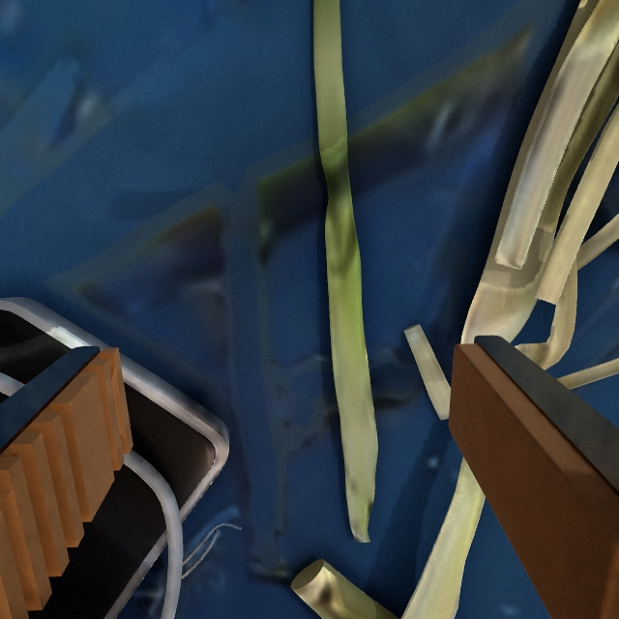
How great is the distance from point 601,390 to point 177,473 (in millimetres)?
129

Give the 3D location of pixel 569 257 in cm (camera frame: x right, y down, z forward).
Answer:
(6.5, -1.3, 12.3)

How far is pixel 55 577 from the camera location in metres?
0.145

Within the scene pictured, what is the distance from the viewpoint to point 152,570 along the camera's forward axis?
0.158 metres

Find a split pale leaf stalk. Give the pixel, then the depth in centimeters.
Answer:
[518, 288], 13.4 centimeters

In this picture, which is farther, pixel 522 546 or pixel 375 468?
pixel 375 468

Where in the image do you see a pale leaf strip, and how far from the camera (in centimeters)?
(415, 335), 14.5 centimeters

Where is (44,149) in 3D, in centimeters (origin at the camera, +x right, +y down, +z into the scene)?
(-7.3, -4.4, 13.6)

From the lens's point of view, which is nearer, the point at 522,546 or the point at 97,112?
the point at 522,546

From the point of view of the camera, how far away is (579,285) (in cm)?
14.6

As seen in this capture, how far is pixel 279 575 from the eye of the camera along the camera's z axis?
6.30 inches

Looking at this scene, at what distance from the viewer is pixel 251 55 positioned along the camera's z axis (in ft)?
0.436

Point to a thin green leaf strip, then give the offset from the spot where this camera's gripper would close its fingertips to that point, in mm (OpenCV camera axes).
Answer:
(330,110), offset (8, -65, 59)

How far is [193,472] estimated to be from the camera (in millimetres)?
140

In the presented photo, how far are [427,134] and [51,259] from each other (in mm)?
112

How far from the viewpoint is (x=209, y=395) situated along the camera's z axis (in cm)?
14.9

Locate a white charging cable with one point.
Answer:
(162, 488)

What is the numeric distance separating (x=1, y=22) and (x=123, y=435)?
123 millimetres

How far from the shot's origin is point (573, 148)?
0.133 m

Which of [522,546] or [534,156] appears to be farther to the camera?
[534,156]
